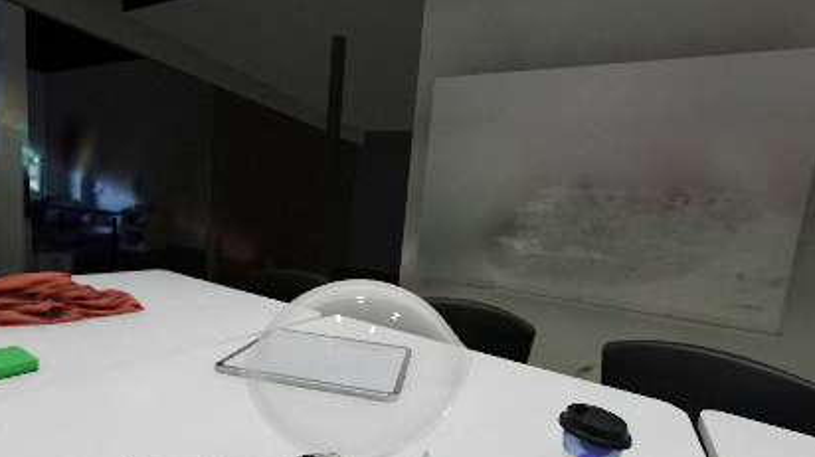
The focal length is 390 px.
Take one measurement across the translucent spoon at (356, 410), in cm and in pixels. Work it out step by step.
Real span ~ 4.8 cm
Edge pixels: (300, 449), (458, 340)
Span in pixels = sqrt((458 - 300)**2 + (449 - 340)**2) = 192 px
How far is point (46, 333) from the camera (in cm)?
84.5
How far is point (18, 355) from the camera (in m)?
0.684
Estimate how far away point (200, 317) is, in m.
1.060
